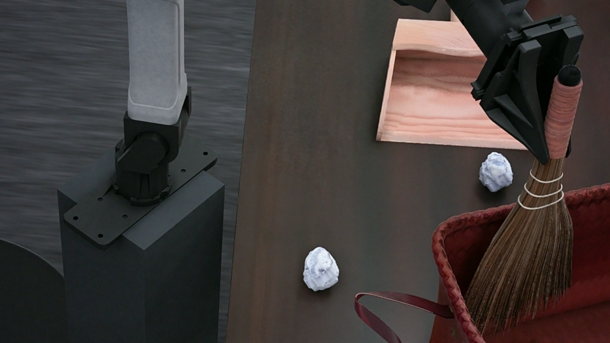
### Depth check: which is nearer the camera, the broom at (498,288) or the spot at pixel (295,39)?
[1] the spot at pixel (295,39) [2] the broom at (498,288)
[2] the broom at (498,288)

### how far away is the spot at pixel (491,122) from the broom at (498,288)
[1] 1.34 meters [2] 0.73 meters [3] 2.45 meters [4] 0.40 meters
[4] 0.40 meters

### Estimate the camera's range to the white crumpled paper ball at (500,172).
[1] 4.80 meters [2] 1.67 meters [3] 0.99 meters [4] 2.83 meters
[2] 1.67 meters

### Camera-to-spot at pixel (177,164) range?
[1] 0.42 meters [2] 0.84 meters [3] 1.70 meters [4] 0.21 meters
[3] 1.70 meters

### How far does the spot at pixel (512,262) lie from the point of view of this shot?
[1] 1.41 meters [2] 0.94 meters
[1] 1.41 meters

